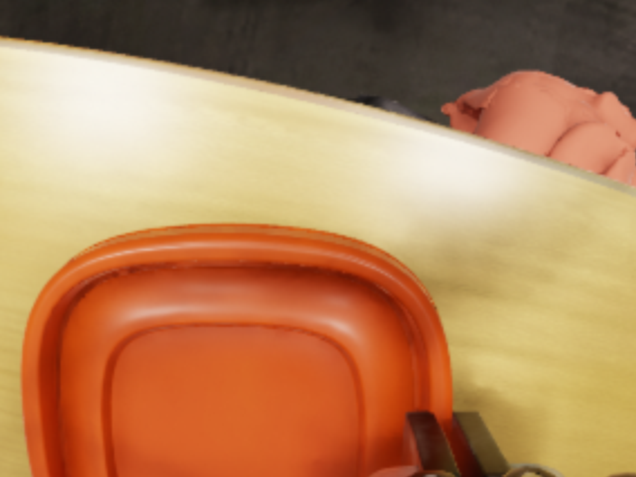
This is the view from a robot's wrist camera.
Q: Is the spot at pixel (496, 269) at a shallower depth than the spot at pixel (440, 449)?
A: nope
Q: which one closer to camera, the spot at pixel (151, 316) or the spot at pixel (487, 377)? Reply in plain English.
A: The spot at pixel (151, 316).
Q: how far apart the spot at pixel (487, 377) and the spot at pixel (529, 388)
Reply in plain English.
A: The distance is about 15 millimeters.
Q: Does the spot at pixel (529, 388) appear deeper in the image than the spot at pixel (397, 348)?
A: yep
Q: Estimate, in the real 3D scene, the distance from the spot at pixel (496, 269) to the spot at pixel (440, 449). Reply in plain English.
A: It's about 70 millimeters.
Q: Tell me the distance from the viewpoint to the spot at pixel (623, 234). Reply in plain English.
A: The depth is 192 millimeters.
